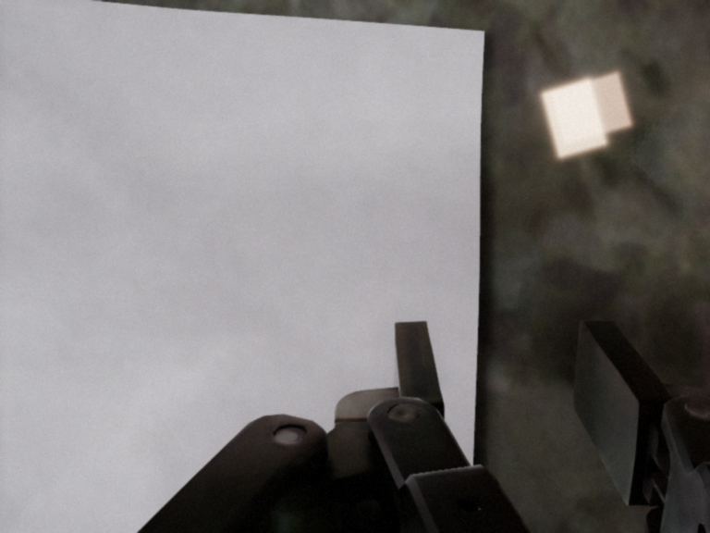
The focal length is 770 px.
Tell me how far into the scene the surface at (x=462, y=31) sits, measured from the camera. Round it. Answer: The camera is 0.19 meters from the surface at (x=462, y=31).
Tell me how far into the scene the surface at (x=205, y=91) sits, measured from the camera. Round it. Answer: The camera is 0.19 meters from the surface at (x=205, y=91).
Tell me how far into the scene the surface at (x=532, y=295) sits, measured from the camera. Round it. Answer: The camera is 0.20 meters from the surface at (x=532, y=295).
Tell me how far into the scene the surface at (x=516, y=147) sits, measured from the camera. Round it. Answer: The camera is 0.19 meters from the surface at (x=516, y=147).
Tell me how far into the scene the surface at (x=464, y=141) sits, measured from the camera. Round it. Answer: The camera is 0.19 meters from the surface at (x=464, y=141).
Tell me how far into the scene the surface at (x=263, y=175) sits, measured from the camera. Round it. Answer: The camera is 0.20 meters from the surface at (x=263, y=175).
